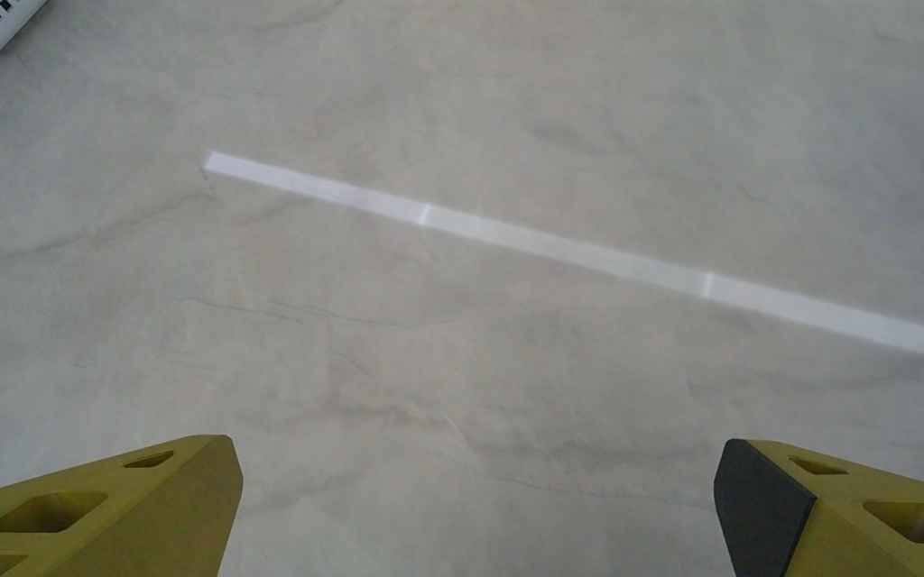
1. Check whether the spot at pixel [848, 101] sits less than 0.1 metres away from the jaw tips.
Nope
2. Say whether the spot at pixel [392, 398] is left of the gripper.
Yep
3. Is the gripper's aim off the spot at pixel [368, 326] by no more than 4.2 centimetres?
Nope
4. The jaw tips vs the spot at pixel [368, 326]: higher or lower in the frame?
In the frame, the jaw tips appear lower than the spot at pixel [368, 326].
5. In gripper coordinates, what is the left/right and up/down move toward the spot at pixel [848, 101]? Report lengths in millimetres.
The in-plane displacement from the gripper axis to the spot at pixel [848, 101] amounts to 169 millimetres to the right and 29 millimetres up.
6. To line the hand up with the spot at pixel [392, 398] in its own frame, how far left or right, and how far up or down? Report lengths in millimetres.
In gripper coordinates, pointing the fingers straight at the spot at pixel [392, 398] calls for a shift of 36 millimetres to the left and 80 millimetres down.
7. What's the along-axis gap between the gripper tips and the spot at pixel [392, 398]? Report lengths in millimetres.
113 millimetres in the pointing direction.
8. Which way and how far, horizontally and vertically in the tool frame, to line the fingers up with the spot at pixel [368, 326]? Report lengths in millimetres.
Move the gripper 49 millimetres to the left and 61 millimetres down.
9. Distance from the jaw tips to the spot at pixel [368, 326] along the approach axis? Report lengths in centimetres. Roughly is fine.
14 centimetres ahead.
